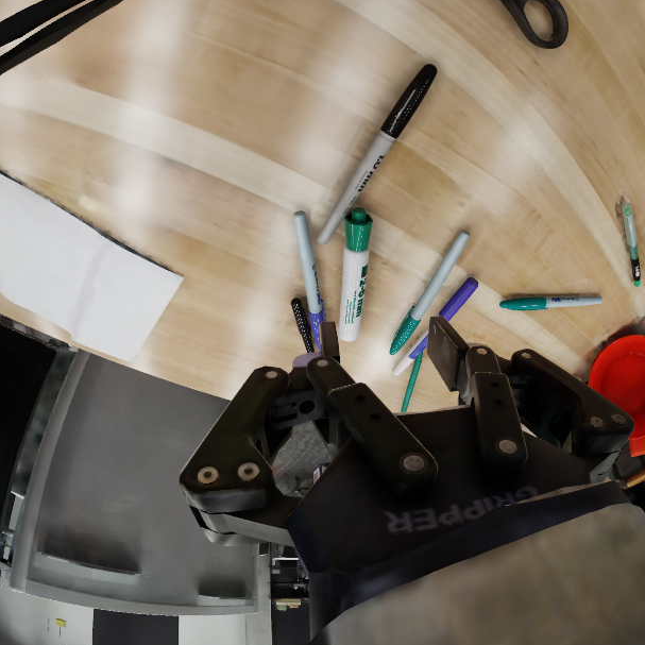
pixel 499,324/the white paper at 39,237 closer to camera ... white paper at 39,237
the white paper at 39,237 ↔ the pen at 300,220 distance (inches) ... 8.8
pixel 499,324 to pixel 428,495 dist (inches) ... 11.5
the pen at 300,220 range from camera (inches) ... 8.5
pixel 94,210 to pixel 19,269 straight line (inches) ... 4.8
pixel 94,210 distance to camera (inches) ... 8.0
